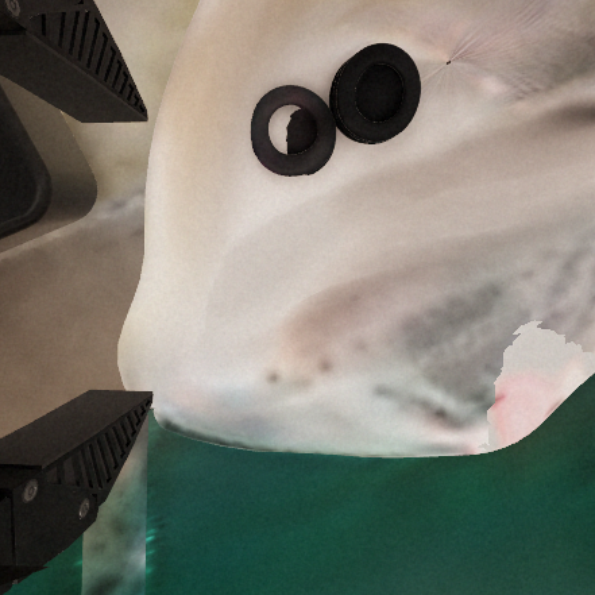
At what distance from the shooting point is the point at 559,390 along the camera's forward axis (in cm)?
28.0

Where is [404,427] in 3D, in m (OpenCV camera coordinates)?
(0.067, 0.081, 0.267)

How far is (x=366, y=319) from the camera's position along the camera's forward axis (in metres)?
0.27

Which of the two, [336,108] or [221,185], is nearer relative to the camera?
[221,185]

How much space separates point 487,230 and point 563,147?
193 mm

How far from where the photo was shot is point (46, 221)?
0.68 metres

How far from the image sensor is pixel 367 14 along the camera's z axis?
0.45 meters

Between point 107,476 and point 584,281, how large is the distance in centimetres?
27.5

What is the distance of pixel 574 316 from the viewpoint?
26.1 cm

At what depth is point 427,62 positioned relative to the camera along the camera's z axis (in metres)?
0.48

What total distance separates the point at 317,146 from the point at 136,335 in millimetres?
285

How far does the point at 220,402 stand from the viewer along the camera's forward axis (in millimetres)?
264

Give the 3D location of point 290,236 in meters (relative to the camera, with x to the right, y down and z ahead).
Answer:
(-0.008, -0.070, 0.492)

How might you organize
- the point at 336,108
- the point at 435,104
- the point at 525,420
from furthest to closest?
the point at 435,104, the point at 336,108, the point at 525,420

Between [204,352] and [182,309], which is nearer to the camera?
[204,352]

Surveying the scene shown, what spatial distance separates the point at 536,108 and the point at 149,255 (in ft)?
1.56

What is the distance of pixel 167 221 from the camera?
0.33 meters
